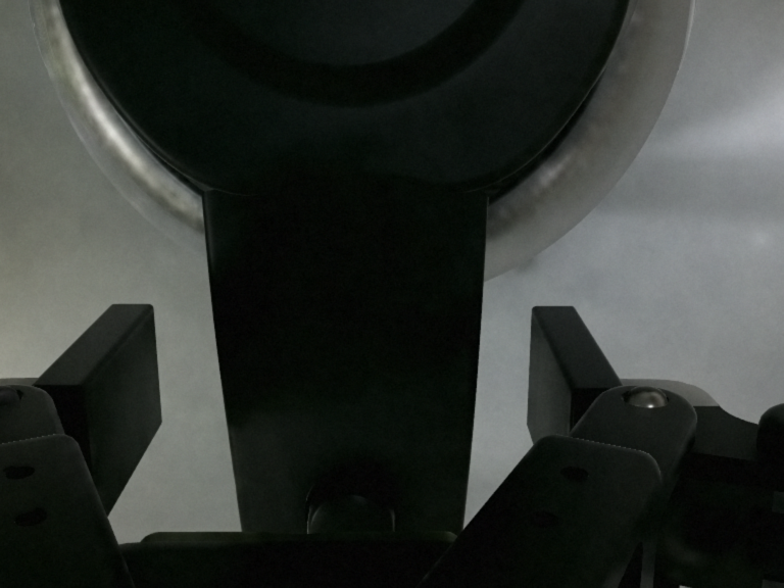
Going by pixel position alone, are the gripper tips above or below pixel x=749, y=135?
below
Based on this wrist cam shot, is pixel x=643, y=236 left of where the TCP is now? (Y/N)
N
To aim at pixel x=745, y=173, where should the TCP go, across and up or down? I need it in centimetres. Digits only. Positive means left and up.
-13.7, 0.6
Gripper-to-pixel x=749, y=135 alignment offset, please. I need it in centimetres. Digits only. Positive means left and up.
-13.7, 1.9
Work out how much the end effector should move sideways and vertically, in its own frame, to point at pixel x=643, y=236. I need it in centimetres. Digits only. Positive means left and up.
-10.3, -1.9
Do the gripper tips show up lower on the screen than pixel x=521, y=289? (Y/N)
Y
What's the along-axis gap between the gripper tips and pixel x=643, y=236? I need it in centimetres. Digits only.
18.8
